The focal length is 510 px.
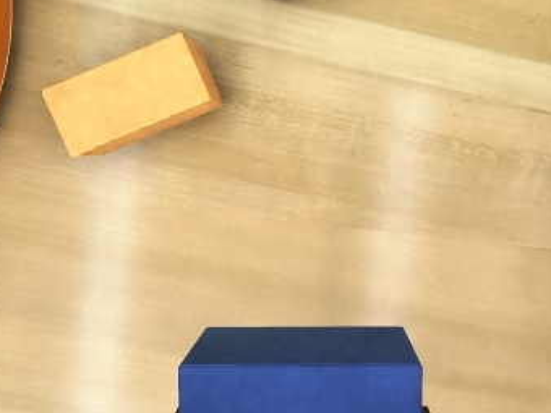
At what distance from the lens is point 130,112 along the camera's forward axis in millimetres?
255

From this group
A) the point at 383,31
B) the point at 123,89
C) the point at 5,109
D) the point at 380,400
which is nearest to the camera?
the point at 380,400

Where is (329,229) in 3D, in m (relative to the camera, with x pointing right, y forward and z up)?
(0.033, 0.296, -0.013)

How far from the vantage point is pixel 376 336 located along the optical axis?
0.584 ft

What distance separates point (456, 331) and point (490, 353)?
1.01 inches

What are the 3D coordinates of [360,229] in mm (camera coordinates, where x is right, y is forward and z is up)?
(51, 295, -13)

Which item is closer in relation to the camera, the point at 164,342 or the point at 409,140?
the point at 409,140

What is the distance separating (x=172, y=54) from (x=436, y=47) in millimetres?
146

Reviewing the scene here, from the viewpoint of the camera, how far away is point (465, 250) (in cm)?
29.2

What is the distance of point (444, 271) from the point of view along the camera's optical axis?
0.295 m

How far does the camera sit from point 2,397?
1.056 feet

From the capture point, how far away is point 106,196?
0.302 meters

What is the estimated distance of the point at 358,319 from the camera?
302 millimetres

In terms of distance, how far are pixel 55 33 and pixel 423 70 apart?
208 mm

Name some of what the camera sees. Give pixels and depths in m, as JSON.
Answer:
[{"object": "orange block", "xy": [130, 96], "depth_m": 0.253}]

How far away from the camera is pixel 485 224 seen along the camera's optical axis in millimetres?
290

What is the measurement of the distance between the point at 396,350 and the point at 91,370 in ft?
0.712

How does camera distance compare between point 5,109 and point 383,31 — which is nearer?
point 383,31
